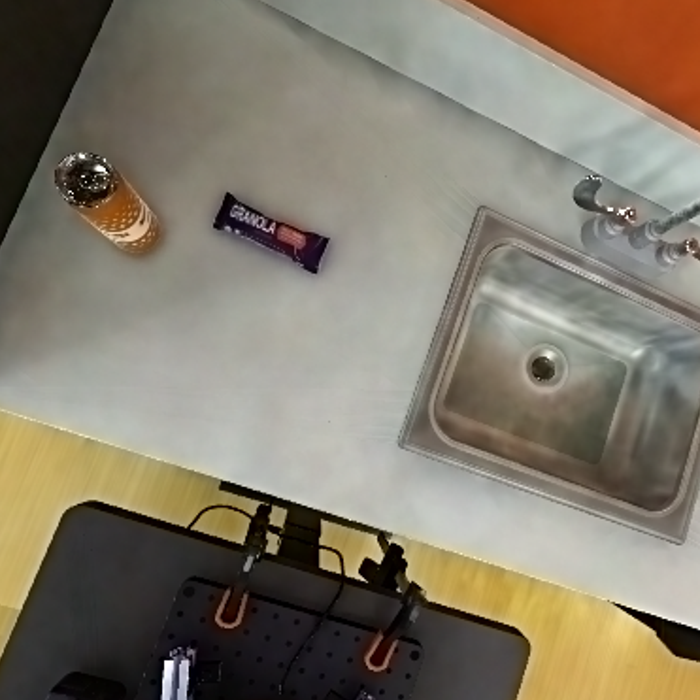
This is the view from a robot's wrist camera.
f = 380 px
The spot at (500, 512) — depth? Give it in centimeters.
47.8cm
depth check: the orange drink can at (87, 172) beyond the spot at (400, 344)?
nope
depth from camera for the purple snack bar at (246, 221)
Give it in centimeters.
51.0cm
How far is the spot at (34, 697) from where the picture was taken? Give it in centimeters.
38.5cm
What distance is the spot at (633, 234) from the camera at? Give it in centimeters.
53.5cm
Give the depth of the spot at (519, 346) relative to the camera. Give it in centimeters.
64.5cm
